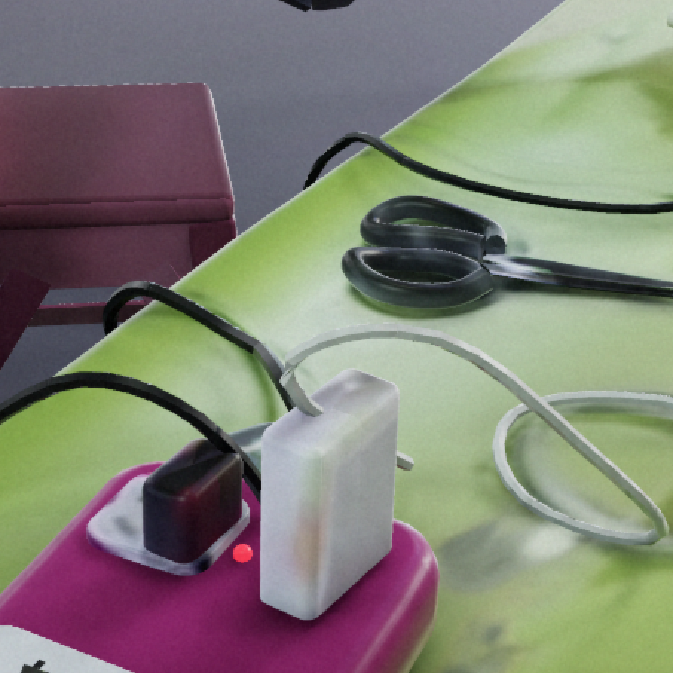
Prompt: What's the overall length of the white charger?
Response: Approx. 6.0 cm.

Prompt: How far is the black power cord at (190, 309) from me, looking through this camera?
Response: Approx. 68.3 cm.

